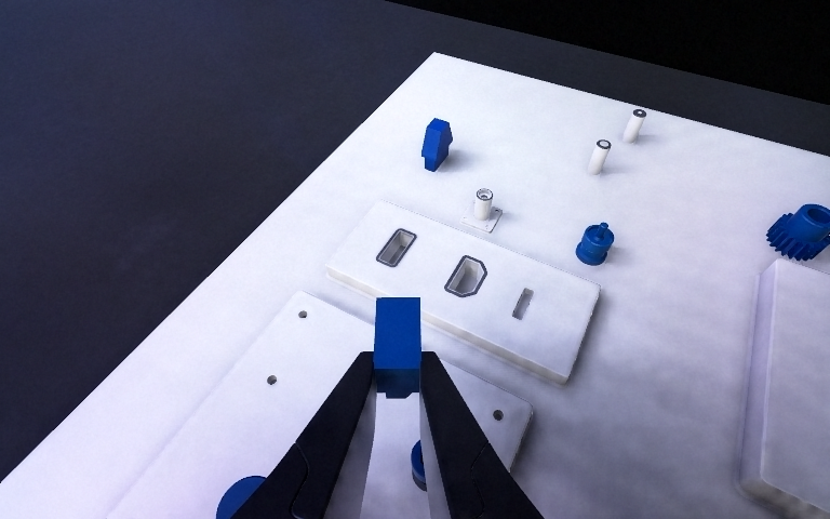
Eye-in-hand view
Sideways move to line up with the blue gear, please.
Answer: Compared with the fingertips, the blue gear sits off to the side by 18.9 centimeters right.
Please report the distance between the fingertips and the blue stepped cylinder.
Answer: Right now, the blue stepped cylinder is 13.4 centimeters from the gripper tips.
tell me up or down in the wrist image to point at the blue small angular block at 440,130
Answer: From the wrist cam's viewpoint, getting the tool on the blue small angular block at 440,130 means going up.
